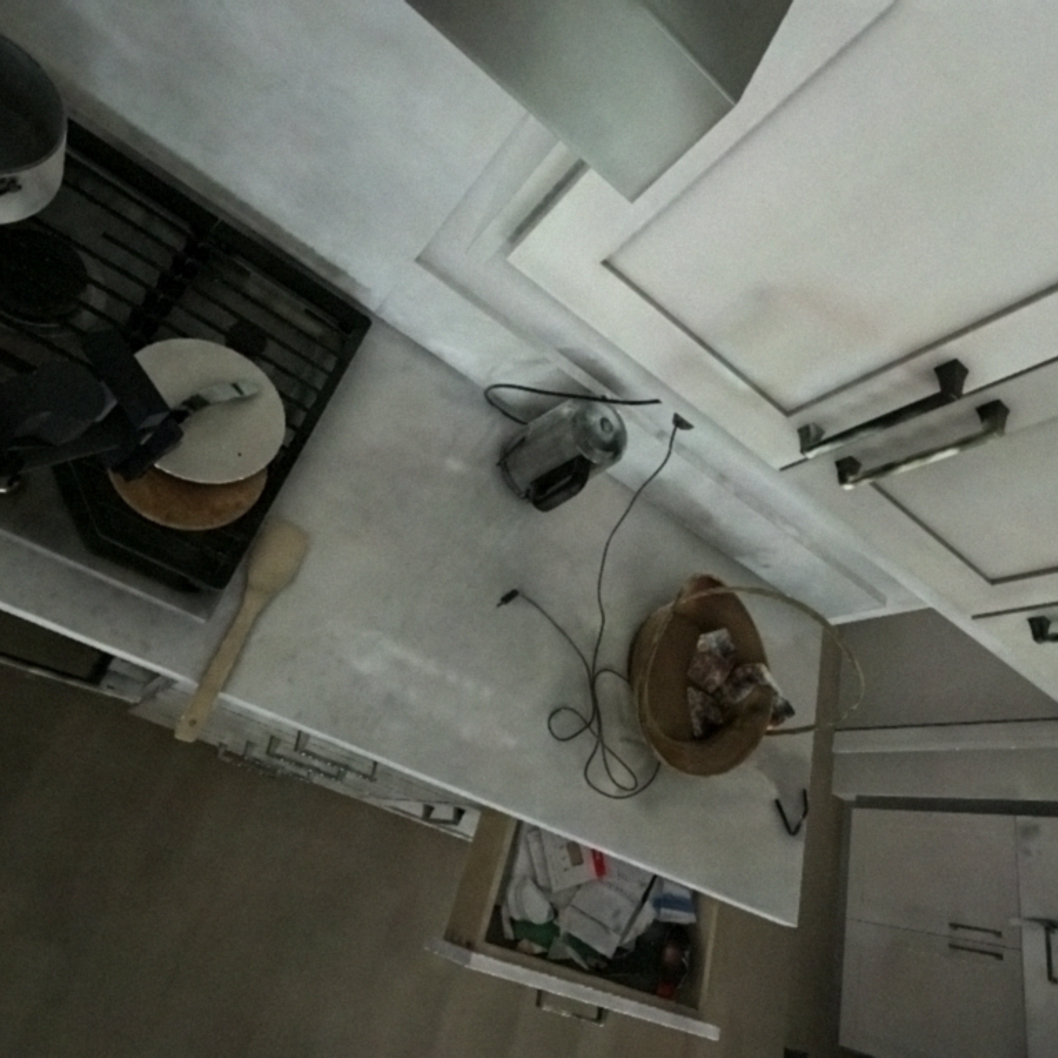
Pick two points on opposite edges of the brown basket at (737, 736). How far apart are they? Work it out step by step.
Actual span ≈ 32.1 cm
Opposite edges: (636, 707), (826, 619)
Span in pixels = √((826 − 636)² + (707 − 619)²) = 209 px
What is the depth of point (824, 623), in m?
1.034
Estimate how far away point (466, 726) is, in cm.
105.0
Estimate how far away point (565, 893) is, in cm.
122.3
